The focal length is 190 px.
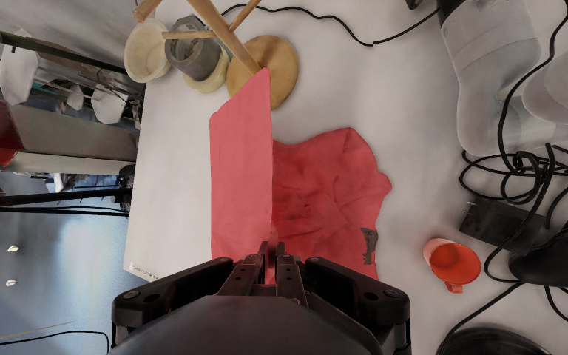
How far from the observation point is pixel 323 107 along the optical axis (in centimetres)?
35.7

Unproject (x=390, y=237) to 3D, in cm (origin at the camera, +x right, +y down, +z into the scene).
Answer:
(18.3, 10.2, 31.6)

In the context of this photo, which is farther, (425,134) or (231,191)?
(425,134)

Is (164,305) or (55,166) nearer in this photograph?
(164,305)

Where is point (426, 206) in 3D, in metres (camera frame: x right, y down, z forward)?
(0.231, 0.047, 0.301)

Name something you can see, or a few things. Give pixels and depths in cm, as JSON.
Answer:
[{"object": "black cable", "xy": [539, 199], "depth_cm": 20.7}, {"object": "orange-red cup", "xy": [454, 266], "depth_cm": 28.3}, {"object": "wooden mug tree", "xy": [273, 58], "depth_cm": 37.7}, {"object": "pale yellow tape roll", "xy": [211, 86], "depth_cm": 41.6}, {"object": "gray tape roll", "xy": [200, 62], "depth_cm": 37.7}]

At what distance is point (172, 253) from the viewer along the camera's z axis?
18.48 inches

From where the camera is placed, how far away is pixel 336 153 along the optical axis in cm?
34.1

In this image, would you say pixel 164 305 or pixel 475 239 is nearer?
pixel 164 305

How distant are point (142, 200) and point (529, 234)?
750mm

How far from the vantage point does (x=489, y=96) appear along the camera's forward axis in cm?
22.9

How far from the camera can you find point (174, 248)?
18.40 inches

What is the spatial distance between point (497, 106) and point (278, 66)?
33.7 centimetres

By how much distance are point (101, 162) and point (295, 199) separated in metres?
1.08

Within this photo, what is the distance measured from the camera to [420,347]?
300mm

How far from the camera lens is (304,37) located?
0.37 metres

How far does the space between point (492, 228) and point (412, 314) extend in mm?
181

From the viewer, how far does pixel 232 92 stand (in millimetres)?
406
